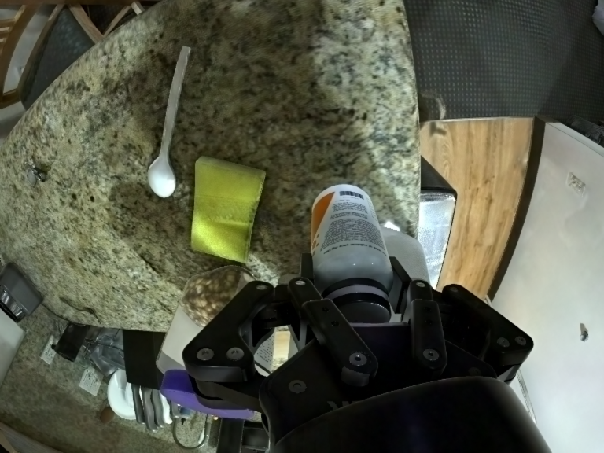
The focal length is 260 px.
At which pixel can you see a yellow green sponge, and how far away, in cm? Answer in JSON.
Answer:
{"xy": [230, 234], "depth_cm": 27.6}

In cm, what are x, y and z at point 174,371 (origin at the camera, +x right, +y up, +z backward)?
(-13.5, -15.4, -22.4)

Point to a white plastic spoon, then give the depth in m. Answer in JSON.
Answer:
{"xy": [163, 189], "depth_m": 0.255}

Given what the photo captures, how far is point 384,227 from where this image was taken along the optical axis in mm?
287

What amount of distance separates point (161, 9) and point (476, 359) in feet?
1.051

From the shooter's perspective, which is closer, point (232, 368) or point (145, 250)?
point (232, 368)

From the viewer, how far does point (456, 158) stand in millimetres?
1182

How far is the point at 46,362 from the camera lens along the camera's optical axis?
0.536 metres

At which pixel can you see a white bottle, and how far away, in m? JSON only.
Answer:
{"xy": [340, 259], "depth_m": 0.136}

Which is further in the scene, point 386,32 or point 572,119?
point 572,119

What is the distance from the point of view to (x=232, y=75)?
0.641 ft

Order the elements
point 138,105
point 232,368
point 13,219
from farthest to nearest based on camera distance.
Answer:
point 13,219 → point 138,105 → point 232,368

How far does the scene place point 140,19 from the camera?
0.509 feet

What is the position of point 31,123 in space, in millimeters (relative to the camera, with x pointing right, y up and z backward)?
(-379, 144, -200)

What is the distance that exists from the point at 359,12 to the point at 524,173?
5.543ft

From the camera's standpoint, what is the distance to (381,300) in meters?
0.122

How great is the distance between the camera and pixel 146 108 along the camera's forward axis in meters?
0.210

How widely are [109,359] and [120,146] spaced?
76.0 centimetres

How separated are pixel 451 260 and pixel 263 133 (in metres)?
1.806

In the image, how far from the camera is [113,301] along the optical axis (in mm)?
425
